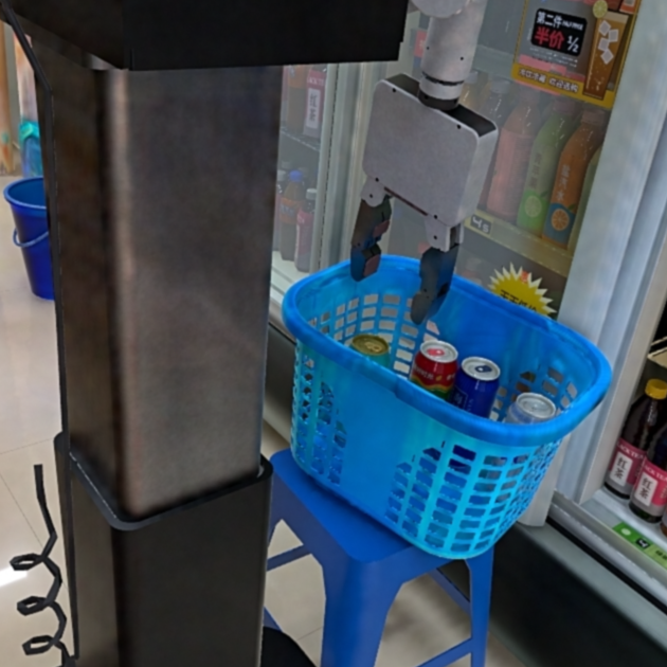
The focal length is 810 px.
### I want to know how far the blue shopping basket seen at <413, 422> is from the camera. Reply in plain English.
Along the camera's viewing axis, the blue shopping basket seen at <413, 422> is 975 millimeters out.

### If I'm looking through this camera, how far away is the point at <640, 307>? Reply in plain English.
The z-distance from the camera to the point at <640, 307> is 1087 millimeters.

### Let me know the depth of the point at <162, 277>. Reply in plain English.
Seen from the camera, the point at <162, 277> lies at a depth of 525 millimeters.

### Camera-wise, the point at <254, 562> or the point at <659, 563>, which is closer? Reply in plain English.
Looking at the point at <254, 562> and the point at <659, 563>, the camera sits closer to the point at <254, 562>.

### What's the range from the camera to the point at <91, 36>? Reply in plain English.
Measured from the camera, the point at <91, 36> is 390 millimeters away.

